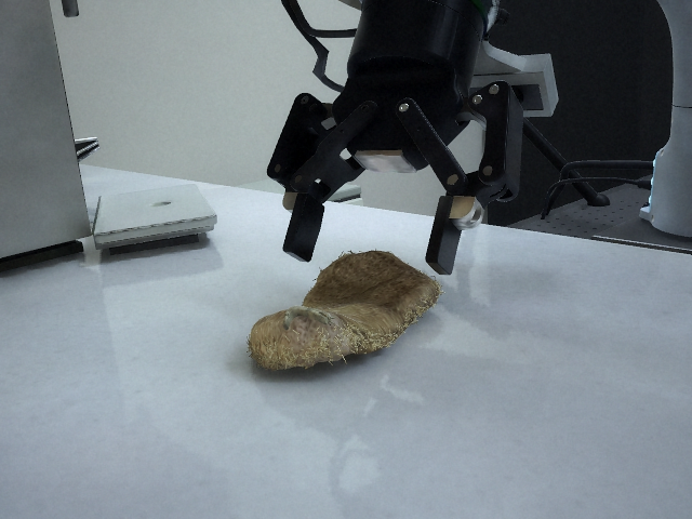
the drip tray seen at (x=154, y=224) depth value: 57.0 centimetres.
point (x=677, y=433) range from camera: 25.7 centimetres.
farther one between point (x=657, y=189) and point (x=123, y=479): Point (x=657, y=189).
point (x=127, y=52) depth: 171.8 centimetres.
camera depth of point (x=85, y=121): 167.9 centimetres.
